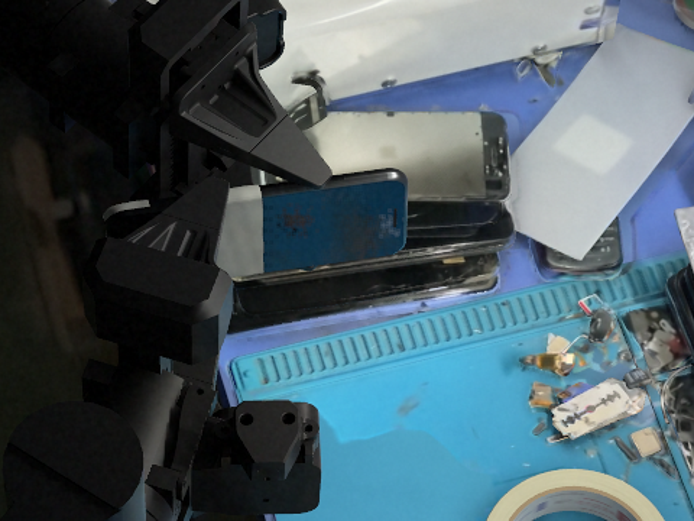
From where this photo was taken, how far away is the cream masking tape roll @ (619,501)? 1.50 m
From where this photo was taken, how far away is the smartphone @ (271,220)? 1.31 m
From where this photo was taken, how far away is the white sheet @ (568,146)? 1.64 m
From where this photo was taken, how far away is point (91,104)? 1.34 m
From where this photo was taken, how far away is point (304,32)? 1.58 m
